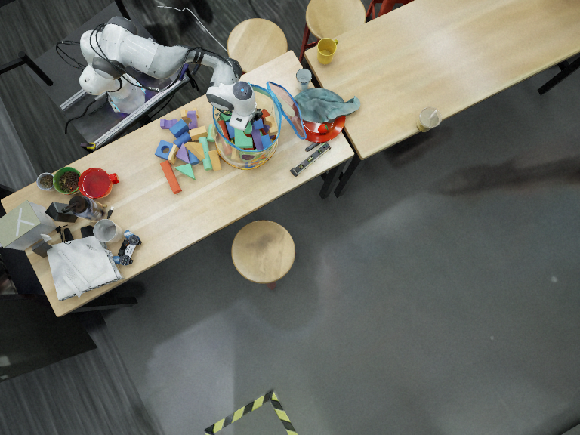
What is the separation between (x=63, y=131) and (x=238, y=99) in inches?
84.66

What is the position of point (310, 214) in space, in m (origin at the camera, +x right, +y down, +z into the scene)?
(0.136, -0.018, 3.193)

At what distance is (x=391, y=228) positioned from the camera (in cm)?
318.0

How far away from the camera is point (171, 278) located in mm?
3124

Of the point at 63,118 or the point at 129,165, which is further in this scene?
the point at 63,118

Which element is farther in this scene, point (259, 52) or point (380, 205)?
point (380, 205)

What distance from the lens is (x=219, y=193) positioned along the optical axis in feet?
7.09

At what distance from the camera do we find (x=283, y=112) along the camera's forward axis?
196.5 cm

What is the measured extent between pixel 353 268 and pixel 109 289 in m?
1.61

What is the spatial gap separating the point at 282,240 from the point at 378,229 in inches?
37.14

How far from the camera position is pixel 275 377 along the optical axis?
302.8 centimetres

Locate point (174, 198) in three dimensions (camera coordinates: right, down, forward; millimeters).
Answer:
(-527, -85, 2153)

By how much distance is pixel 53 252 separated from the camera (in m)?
2.04

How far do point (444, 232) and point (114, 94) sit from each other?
2218 mm

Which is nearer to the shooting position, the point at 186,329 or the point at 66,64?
the point at 66,64

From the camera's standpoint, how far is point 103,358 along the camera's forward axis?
3.04 m

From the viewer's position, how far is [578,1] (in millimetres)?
2364
